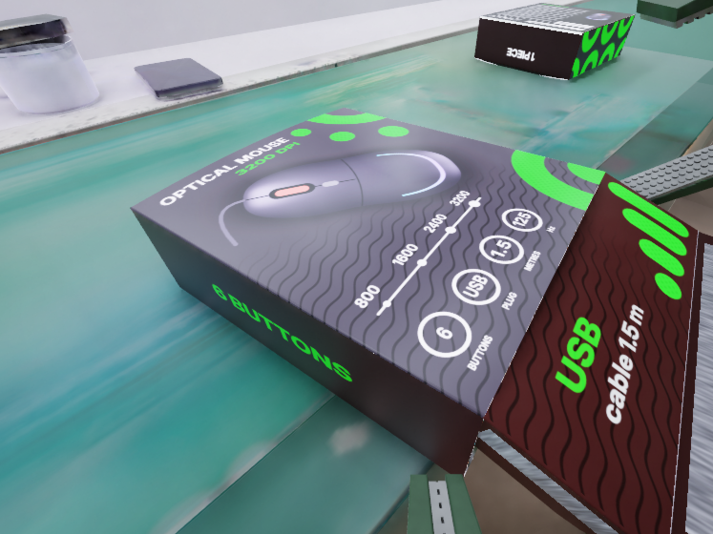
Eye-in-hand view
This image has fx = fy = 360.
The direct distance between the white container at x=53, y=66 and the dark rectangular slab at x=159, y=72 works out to 4.3 inches.
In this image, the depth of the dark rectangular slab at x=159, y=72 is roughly 19.4 inches.
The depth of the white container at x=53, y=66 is 16.3 inches.
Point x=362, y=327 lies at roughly 4.6 inches from the camera.
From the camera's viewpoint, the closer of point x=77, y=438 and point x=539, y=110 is point x=77, y=438.
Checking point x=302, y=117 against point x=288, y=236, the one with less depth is point x=288, y=236.
